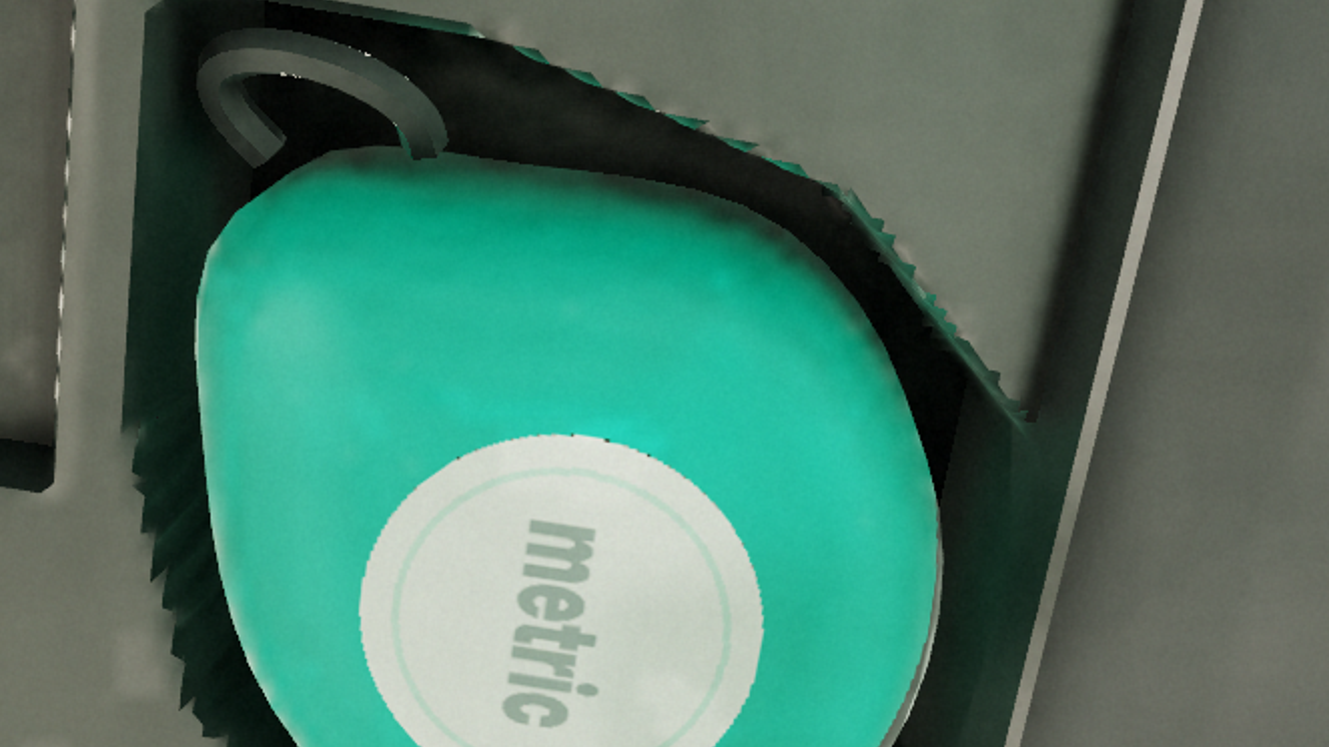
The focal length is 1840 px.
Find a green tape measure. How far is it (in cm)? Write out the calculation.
Location: (682, 611)
Edges: (206, 470), (930, 470)
Size in pixels = 930 - 206 = 724 px
True size ~ 5.4 cm
Depth = focal length * true size / size in pixels = 1840 * 5.4 / 724 = 13.7 cm
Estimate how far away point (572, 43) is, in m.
0.132
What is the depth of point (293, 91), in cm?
15.8
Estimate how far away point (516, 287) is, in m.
0.130
